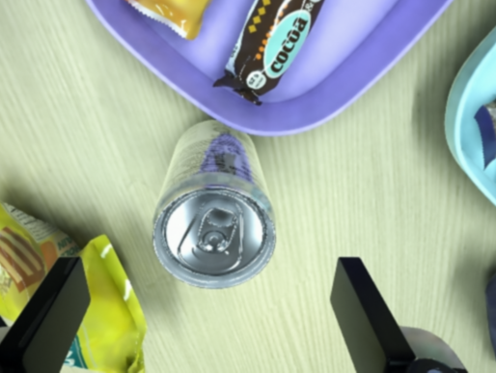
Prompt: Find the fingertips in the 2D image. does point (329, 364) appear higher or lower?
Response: lower

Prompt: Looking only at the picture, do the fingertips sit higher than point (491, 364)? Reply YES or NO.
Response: YES

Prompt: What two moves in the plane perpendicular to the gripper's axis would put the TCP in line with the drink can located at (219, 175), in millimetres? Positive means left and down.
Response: [-3, -22]

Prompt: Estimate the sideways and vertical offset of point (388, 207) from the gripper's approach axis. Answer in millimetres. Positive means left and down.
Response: [-135, 52]

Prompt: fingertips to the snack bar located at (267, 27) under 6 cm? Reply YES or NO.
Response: NO

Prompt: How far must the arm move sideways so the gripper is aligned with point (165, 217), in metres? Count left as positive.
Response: 0.020

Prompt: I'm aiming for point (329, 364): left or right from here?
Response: right

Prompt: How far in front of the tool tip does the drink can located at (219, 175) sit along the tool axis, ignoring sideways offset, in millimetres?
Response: 25

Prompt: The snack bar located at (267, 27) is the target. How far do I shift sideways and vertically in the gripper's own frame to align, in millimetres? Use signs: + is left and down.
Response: [-29, -76]

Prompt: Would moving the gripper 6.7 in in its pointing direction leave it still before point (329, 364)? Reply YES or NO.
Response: NO

